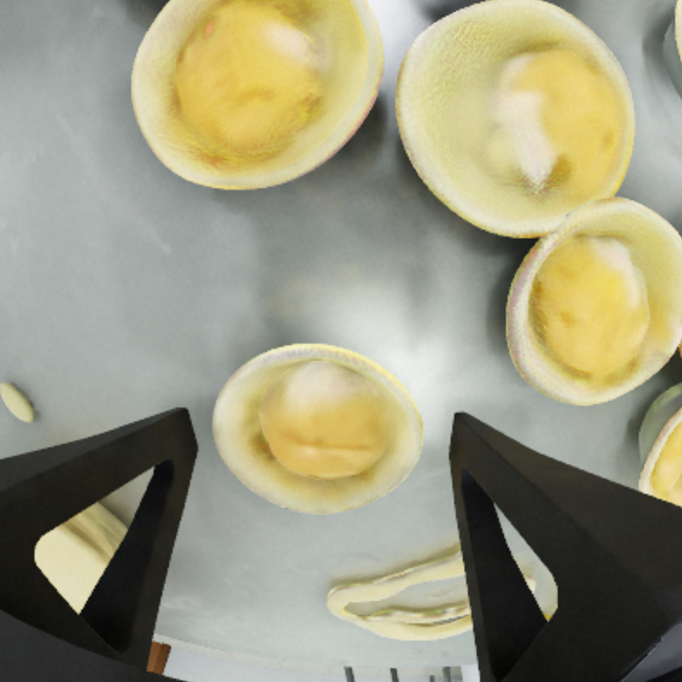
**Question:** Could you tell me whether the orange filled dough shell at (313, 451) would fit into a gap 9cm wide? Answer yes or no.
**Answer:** yes

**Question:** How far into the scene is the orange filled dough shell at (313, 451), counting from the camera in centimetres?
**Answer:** roughly 10.2cm

